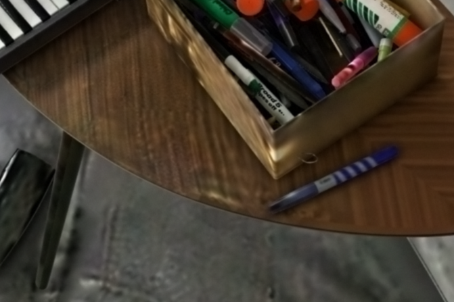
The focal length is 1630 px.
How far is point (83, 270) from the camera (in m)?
2.058
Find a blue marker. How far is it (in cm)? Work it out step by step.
Pixel: (306, 192)
Endpoints: (269, 210), (397, 148)
Apparent size = √((397 - 269)² + (210 - 148)²) = 142 px
True size ≈ 13.7 cm
Depth = focal length · true size / apparent size = 1630 · 13.7 / 142 = 157.3 cm
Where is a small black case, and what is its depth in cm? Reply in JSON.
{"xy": [13, 218], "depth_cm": 205.5}
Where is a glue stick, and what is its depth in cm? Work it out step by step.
Pixel: (405, 30)
Endpoints: (367, 21), (383, 0)
Apparent size = √((383 - 367)² + (21 - 0)²) = 26 px
True size ≈ 2.6 cm
Depth = focal length · true size / apparent size = 1630 · 2.6 / 26 = 163.0 cm
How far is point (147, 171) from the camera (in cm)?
157.0
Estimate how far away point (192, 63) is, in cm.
160.1
